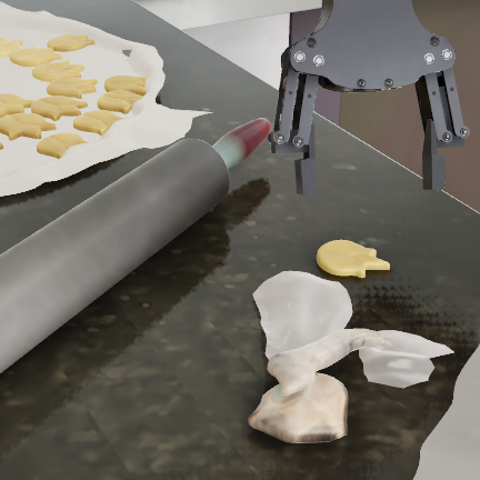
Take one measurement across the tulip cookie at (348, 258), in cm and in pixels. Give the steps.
Physical size ≈ 4.3 cm
Endpoints: (316, 255), (386, 262)
Apparent size = √((386 - 316)² + (262 - 255)²) = 70 px
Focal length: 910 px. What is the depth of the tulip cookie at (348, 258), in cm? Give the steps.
Depth = focal length · physical size / apparent size = 910 · 4.3 / 70 = 55.9 cm
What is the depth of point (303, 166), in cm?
47.8
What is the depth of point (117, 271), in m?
0.509
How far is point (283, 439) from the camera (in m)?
0.419
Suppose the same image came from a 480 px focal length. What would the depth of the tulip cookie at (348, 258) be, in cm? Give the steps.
Depth = focal length · physical size / apparent size = 480 · 4.3 / 70 = 29.5 cm
